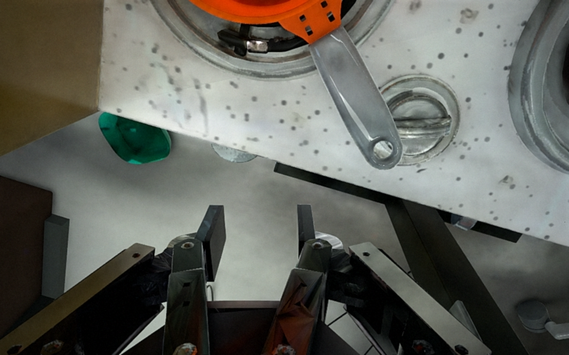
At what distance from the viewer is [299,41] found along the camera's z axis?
0.172 metres

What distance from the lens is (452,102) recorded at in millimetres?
192

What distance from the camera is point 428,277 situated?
544mm

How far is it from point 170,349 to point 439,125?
0.161 metres

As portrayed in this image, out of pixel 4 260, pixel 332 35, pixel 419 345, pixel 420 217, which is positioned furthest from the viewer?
pixel 4 260

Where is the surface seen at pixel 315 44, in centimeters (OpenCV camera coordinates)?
(1.3, -5.4, 14.3)

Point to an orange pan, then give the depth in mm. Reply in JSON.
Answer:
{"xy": [367, 115], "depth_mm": 148}

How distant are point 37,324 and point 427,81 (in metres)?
0.196

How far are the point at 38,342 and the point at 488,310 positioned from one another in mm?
531

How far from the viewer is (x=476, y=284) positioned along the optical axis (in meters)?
0.526

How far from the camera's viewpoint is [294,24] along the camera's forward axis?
143 mm

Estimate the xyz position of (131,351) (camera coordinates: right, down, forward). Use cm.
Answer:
(-4.3, 4.9, 9.9)

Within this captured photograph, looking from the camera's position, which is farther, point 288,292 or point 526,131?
point 526,131

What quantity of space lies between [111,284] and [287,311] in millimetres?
63

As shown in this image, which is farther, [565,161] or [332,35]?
[565,161]

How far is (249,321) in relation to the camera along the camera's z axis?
0.356ft

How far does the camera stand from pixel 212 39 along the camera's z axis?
0.185 metres

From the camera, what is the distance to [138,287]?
0.451ft
